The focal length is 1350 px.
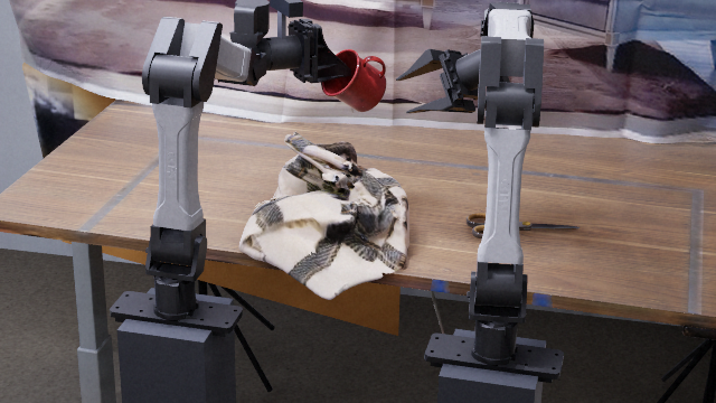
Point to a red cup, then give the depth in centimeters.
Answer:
[350,88], 230.9 centimeters

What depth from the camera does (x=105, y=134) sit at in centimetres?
276.7

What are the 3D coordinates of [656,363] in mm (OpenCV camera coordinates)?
(805, 437, 3640)

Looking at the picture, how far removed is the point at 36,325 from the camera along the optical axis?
3775 millimetres

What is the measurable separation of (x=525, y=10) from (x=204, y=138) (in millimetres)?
884

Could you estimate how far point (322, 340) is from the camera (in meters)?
3.720

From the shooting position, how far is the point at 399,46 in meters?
2.737

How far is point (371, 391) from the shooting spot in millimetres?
3494

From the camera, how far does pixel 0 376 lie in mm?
3532

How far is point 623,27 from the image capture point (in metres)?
2.685

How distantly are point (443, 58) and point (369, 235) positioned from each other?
1.062 feet

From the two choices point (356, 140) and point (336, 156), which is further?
point (356, 140)

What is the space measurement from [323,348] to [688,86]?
1.390 m

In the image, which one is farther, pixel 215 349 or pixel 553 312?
pixel 553 312

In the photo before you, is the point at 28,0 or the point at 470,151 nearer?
the point at 470,151

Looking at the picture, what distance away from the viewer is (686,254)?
2314 millimetres

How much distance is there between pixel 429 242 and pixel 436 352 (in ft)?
1.237

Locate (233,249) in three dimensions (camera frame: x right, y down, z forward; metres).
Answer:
(-0.214, 0.081, 2.308)
